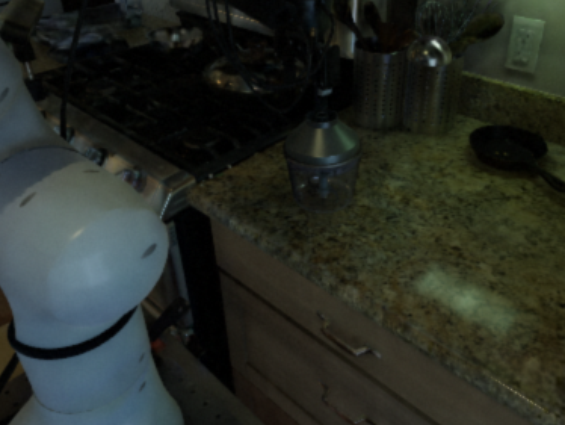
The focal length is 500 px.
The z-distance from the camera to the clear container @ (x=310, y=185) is 84.0 centimeters.
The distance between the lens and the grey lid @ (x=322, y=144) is 80.6 centimeters.
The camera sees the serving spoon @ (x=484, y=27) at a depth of 91.7 centimeters.
